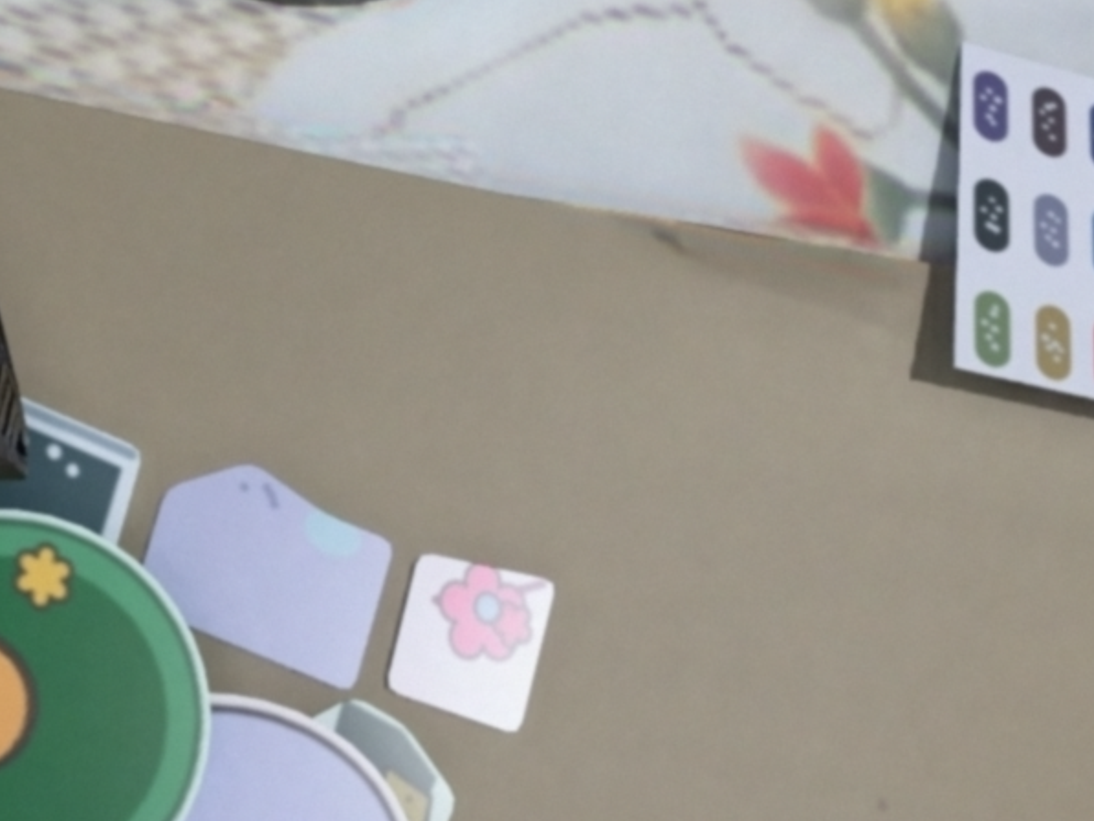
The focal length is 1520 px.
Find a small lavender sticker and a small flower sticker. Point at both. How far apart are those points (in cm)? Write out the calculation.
Small lavender sticker: at (292, 598), depth ≈ 21.5 cm
Small flower sticker: at (455, 649), depth ≈ 21.9 cm
Difference across the image ≈ 2.4 cm
Depth difference = 21.9 - 21.5 = 0.4 cm
Total distance = √(difference across the image² + depth difference²) = √(2.4² + 0.4²) = 2.4 cm
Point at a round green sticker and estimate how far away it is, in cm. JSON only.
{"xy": [2, 642], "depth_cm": 20.2}
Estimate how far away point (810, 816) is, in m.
0.230
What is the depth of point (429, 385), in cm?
22.5
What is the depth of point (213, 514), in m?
0.214
